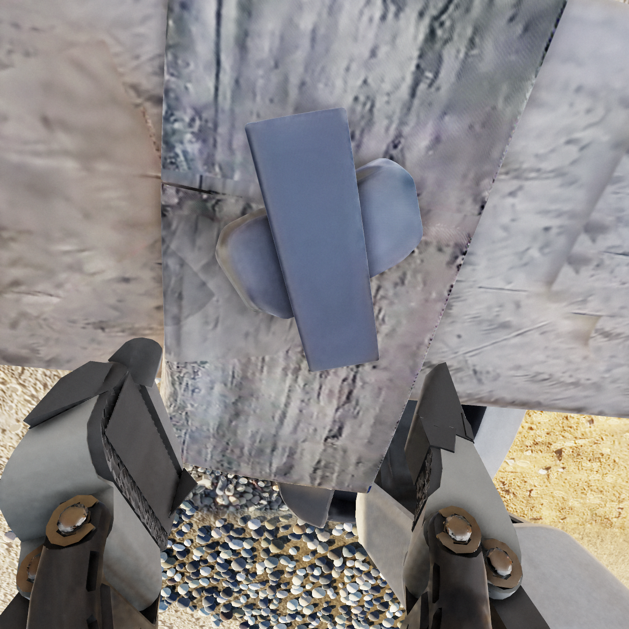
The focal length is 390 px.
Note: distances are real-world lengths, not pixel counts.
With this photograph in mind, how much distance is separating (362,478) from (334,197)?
0.270 meters

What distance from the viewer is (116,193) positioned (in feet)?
0.874

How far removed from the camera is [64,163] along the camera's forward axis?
0.255m

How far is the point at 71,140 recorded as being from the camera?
24.9 cm

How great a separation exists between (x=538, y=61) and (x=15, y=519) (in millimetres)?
288

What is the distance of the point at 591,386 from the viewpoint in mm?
376

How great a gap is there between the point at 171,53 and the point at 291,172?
0.097 meters

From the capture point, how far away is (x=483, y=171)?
238mm

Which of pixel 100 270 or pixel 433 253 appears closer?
pixel 433 253

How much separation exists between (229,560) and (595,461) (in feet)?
5.246

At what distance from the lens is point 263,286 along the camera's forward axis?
238 millimetres

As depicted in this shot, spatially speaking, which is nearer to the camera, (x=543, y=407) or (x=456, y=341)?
(x=456, y=341)

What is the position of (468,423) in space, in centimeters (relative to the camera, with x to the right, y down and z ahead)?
(4.1, 2.9, 10.3)

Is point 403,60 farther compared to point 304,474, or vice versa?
point 304,474

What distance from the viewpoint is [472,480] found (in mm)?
92

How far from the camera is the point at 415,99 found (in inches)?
8.59

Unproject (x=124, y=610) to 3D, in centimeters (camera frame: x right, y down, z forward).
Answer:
(-3.5, 5.4, 7.1)
